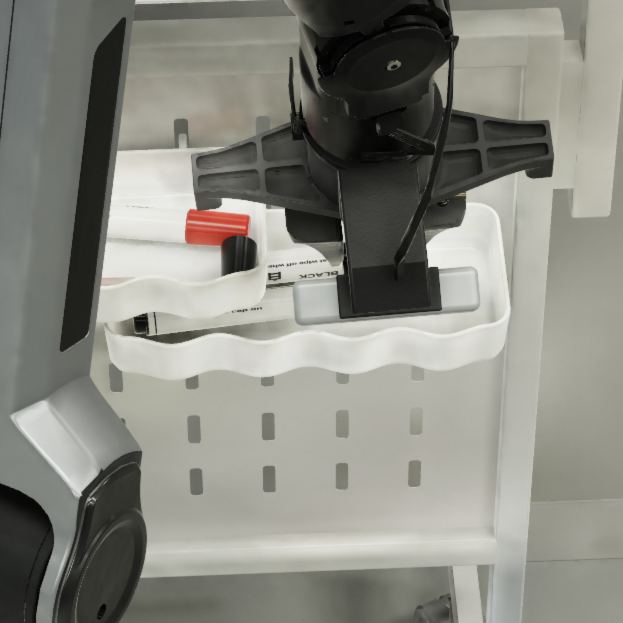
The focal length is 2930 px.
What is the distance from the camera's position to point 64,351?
0.98 m

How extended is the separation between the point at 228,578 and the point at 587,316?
34.8 cm

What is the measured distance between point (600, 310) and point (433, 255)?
502 mm

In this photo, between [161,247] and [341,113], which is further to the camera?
[161,247]

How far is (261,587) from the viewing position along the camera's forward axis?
2.11 meters

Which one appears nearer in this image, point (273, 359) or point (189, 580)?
point (273, 359)

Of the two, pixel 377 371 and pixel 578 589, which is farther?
pixel 578 589

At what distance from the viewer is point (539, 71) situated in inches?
54.83

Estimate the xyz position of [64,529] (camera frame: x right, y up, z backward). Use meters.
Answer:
(-0.083, -0.073, -0.981)

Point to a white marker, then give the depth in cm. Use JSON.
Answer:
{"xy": [163, 220], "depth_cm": 141.1}

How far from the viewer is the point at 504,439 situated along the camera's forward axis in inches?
61.70

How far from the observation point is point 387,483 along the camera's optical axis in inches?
63.08

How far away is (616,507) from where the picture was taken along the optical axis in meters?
2.09

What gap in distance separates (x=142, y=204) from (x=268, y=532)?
0.862 feet

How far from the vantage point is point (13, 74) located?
92.9 centimetres

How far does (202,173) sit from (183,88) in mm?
105

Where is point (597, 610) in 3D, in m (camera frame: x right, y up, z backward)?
(0.205, -0.214, -2.095)

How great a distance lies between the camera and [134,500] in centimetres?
100.9
